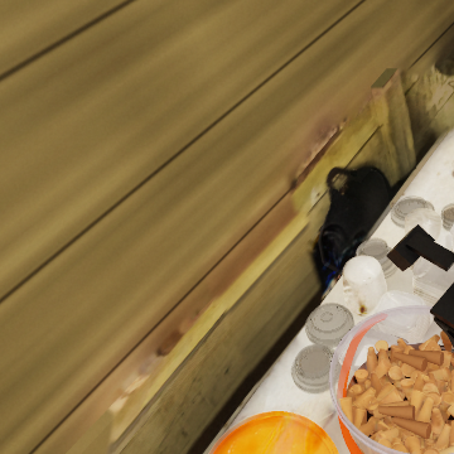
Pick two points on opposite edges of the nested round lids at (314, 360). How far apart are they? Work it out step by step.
Physical span ≈ 5.4 cm
Edge pixels: (298, 368), (330, 353)
Span in pixels = sqrt((330 - 298)^2 + (368 - 353)^2) = 35 px
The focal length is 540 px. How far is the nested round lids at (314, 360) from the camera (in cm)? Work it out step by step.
Depth = focal length * physical span / span in pixels = 540 * 5.4 / 35 = 83.3 cm
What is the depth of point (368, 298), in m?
0.879
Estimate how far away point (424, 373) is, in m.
0.636
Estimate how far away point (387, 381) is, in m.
0.681
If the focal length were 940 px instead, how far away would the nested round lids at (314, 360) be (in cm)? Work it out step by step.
Depth = focal length * physical span / span in pixels = 940 * 5.4 / 35 = 145.0 cm
